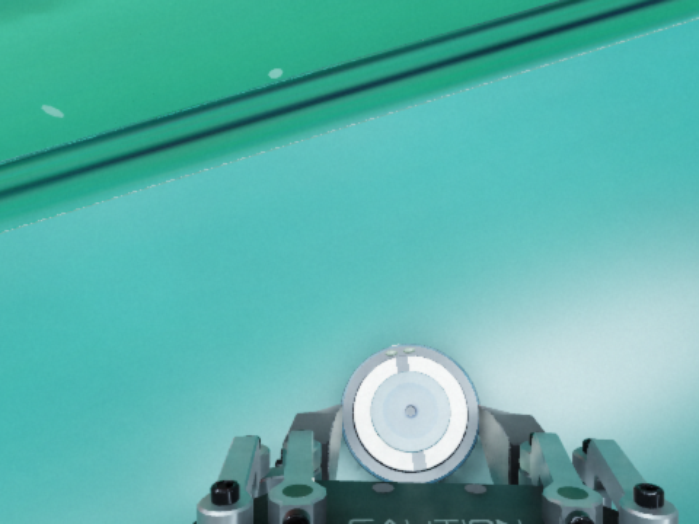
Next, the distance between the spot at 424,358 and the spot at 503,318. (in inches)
1.5 inches
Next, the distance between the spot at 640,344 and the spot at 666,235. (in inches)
1.9 inches
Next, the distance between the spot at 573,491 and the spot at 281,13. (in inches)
10.2 inches
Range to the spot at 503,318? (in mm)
241 millimetres
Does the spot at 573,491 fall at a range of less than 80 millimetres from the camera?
No
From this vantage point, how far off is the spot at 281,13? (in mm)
304 millimetres
